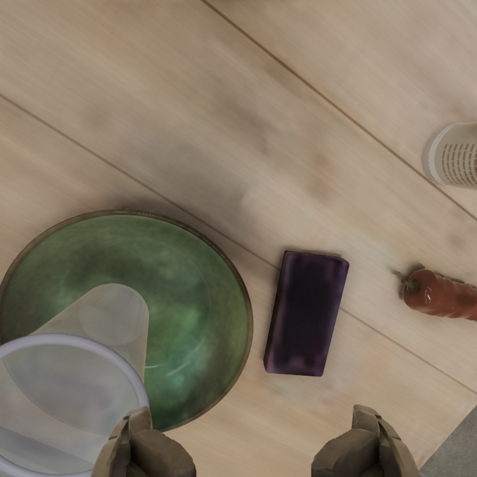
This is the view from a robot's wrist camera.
Q1. Along the gripper's pointing direction, would the reddish-brown pepper seen at column 446, row 300 lie beyond a 0.08 m advance?
A1. Yes.

Q2. You're trying to reach the reddish-brown pepper seen at column 446, row 300. Move left or right?
A2. Right.

Q3. Is the gripper's aim off the dark purple rectangular block by no more than 0.04 m?
A3. No.

Q4. Is pixel column 461, row 108 positioned less than 0.8 m from the arm's fingertips?
A4. Yes.

Q5. Distance from the jaw tips to the dark purple rectangular block along the approach axis? I need it in meters.
A5. 0.131 m.

Q6. Identify whether pixel column 26, row 286 is left or right of the gripper in the image.
A6. Left.

Q7. Project the fingertip-to-pixel column 26, row 286 vector onto the approach axis: how long is it? I need it in meters.
A7. 0.075 m.

